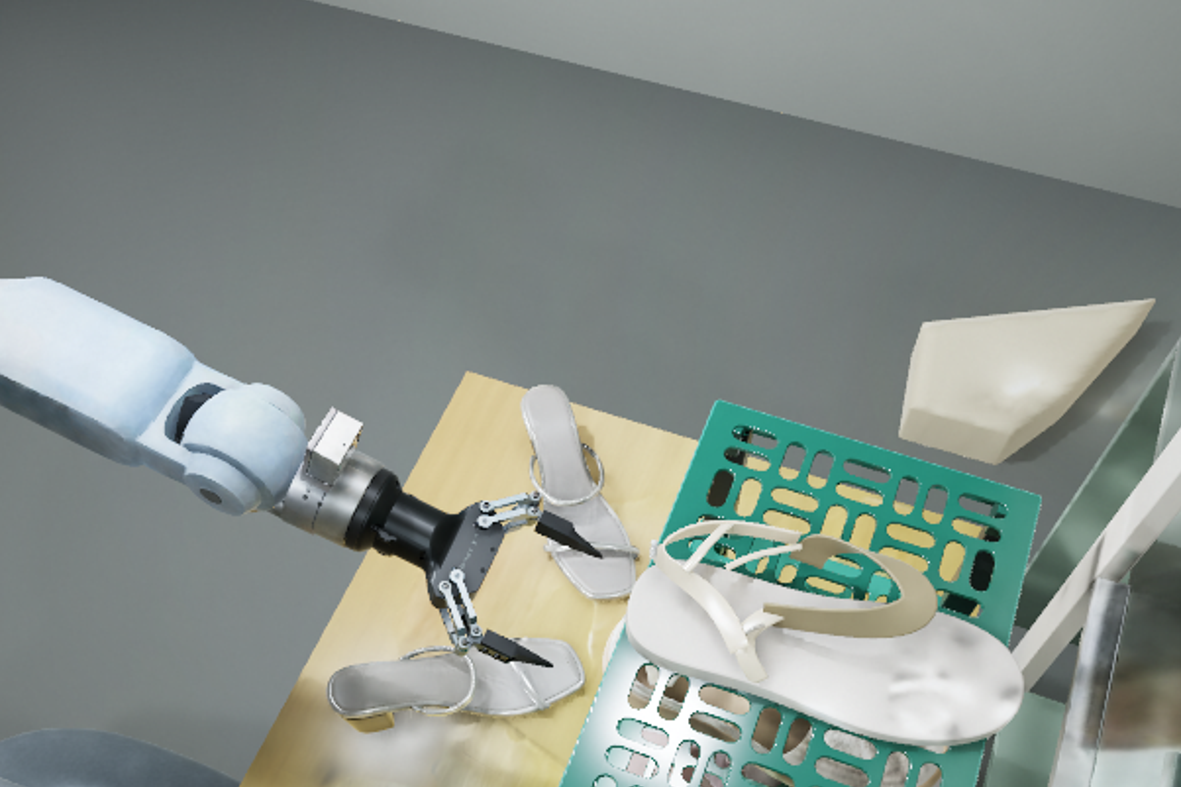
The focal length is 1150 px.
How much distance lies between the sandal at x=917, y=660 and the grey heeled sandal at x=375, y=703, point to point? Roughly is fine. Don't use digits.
Twenty-three inches.
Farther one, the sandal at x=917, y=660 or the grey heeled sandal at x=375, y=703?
The grey heeled sandal.
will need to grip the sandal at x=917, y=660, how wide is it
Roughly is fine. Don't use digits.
Five inches.
